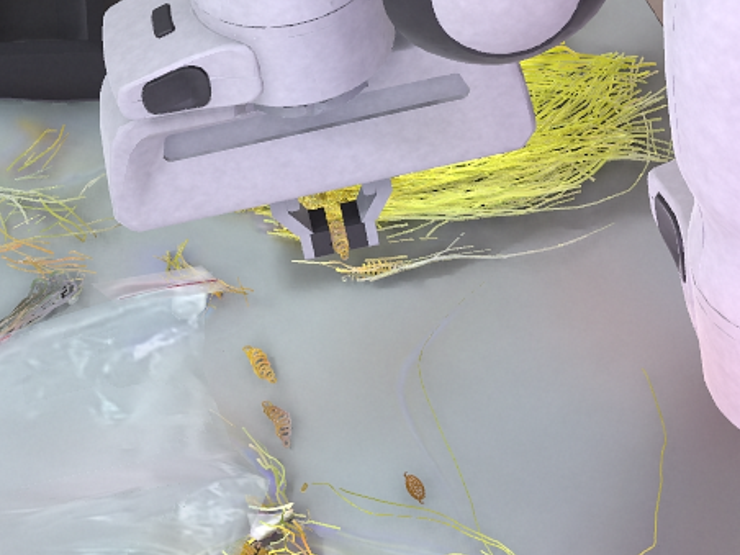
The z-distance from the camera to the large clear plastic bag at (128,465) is 1.70 m.
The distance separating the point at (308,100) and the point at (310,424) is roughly 0.17 m.
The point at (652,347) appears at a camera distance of 1.73 m.
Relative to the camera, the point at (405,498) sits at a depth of 1.68 m.
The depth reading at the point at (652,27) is 1.91 m.
